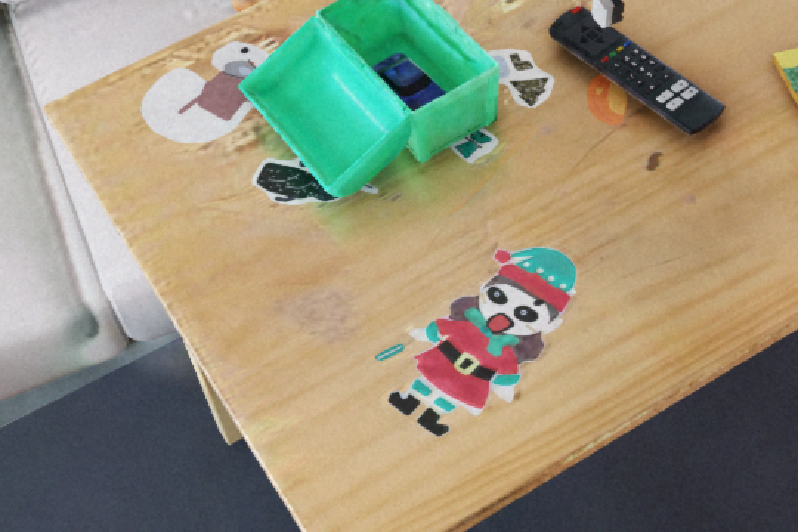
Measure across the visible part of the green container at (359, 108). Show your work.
Physical size ≈ 15.6 cm
Edges: (298, 157), (457, 22)
Size in the image = √((457 − 298)² + (157 − 22)²) = 209 px
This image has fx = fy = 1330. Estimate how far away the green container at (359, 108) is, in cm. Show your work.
Depth = focal length × physical size ÷ size in the image = 1330 × 15.6 ÷ 209 = 99.3 cm
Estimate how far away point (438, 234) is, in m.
0.947
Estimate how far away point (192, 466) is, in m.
1.415
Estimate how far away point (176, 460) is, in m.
1.422
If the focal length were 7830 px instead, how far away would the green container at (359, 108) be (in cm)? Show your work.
Depth = focal length × physical size ÷ size in the image = 7830 × 15.6 ÷ 209 = 584.4 cm
